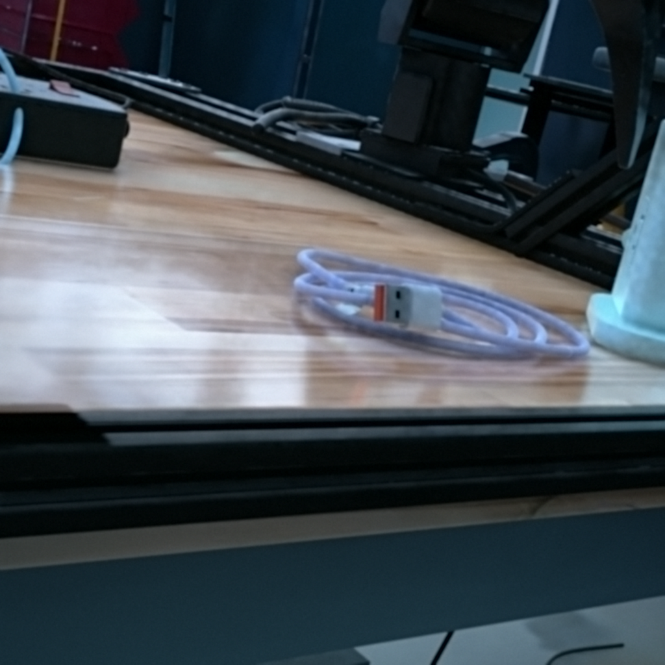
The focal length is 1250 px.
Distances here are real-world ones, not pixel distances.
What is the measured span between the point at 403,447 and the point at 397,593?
0.12 metres

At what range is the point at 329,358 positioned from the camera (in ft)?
1.22

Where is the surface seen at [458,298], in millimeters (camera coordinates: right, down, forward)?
(49, -13, 490)

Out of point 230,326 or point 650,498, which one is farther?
point 650,498

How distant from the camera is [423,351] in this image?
407 mm

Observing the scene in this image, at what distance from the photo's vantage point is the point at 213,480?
286 mm

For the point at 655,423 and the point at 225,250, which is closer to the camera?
the point at 655,423

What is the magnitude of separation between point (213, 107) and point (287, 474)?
0.75 meters

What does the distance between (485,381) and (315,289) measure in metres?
0.07

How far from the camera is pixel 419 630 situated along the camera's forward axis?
1.417 feet

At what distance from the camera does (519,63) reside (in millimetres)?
775

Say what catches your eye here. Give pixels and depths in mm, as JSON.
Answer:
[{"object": "purple coiled cable", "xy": [403, 295], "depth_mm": 393}, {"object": "light blue cable", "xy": [16, 134], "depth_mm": 594}]

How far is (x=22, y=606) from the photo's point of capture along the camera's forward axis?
1.077ft

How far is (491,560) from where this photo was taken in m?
0.44

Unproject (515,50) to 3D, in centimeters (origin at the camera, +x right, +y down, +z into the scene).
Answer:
(11.4, -17.5, 78.0)

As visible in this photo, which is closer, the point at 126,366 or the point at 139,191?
the point at 126,366

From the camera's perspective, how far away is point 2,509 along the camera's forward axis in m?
0.25
